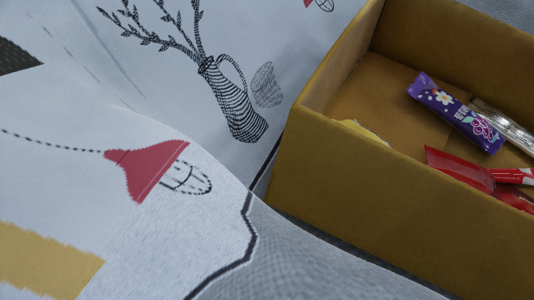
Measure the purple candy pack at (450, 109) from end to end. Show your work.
True span ≈ 11.1 cm
Opposite edges: (414, 81), (499, 147)
Span in the image = √((499 − 414)² + (147 − 81)²) = 108 px
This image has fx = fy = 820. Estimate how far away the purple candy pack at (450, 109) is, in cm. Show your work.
Depth = focal length × true span / span in the image = 820 × 11.1 / 108 = 84.3 cm
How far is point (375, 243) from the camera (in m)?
0.726
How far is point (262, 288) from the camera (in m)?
0.489
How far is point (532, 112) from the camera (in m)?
0.901
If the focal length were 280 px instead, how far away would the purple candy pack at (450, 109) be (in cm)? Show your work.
Depth = focal length × true span / span in the image = 280 × 11.1 / 108 = 28.8 cm
